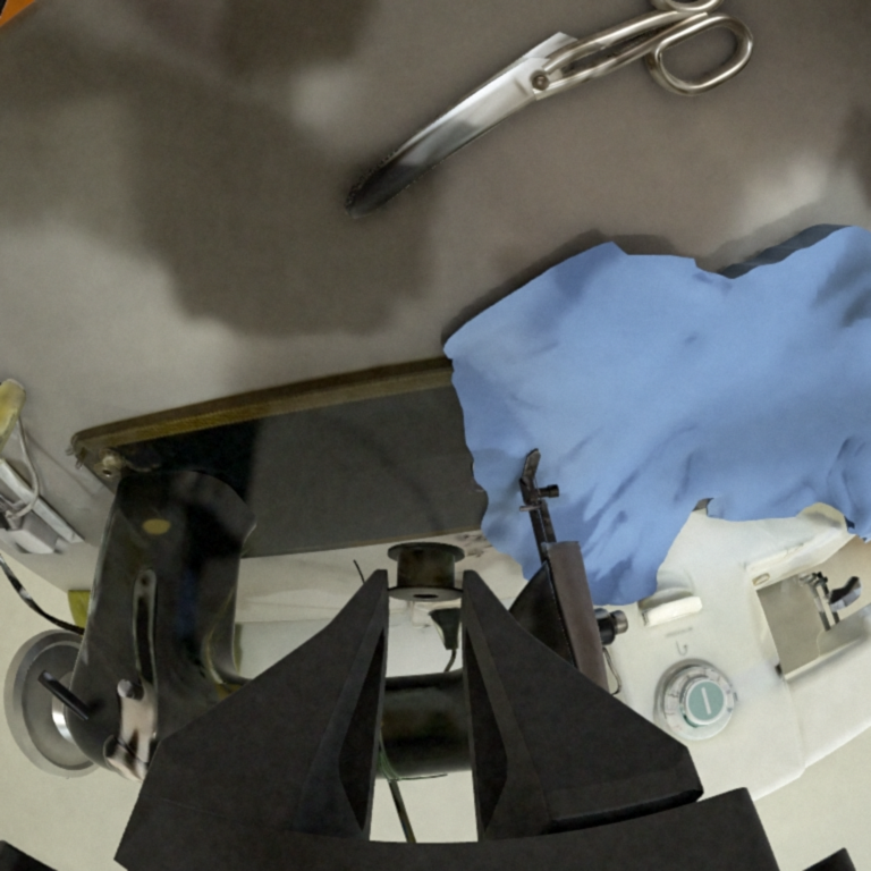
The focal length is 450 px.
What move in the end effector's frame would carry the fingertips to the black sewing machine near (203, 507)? Measured from the fingertips in gripper coordinates, the black sewing machine near (203, 507) lies 14.2cm left, 6.4cm down and 13.1cm forward.
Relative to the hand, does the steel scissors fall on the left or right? Horizontally, the steel scissors are offset from the gripper to the right.
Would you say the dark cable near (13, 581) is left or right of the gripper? To reach the dark cable near (13, 581), the hand has to go left.
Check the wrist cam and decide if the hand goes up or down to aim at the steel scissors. Aiming the end effector at the steel scissors requires, in the camera image, a move up.
